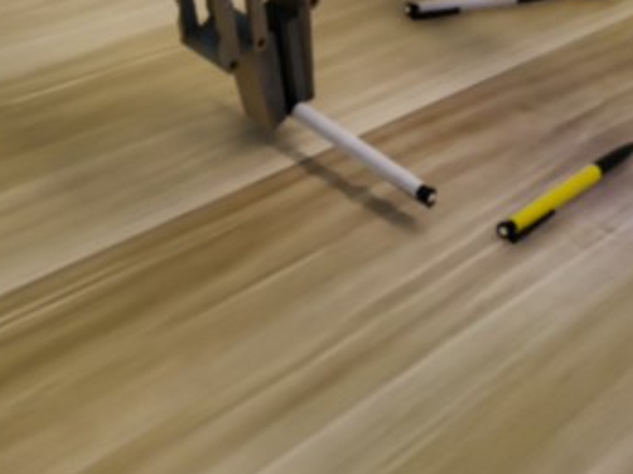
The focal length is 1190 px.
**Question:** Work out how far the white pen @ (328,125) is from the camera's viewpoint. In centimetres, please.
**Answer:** 60.5 centimeters

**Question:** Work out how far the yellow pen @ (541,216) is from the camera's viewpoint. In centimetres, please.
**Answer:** 60.9 centimeters

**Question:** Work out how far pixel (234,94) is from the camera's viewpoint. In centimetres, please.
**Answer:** 66.1 centimeters

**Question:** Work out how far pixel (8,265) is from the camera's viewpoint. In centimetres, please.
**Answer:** 51.7 centimeters

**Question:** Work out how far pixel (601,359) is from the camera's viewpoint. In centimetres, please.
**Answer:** 53.1 centimeters

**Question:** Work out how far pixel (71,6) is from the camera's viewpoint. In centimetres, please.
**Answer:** 71.1 centimeters

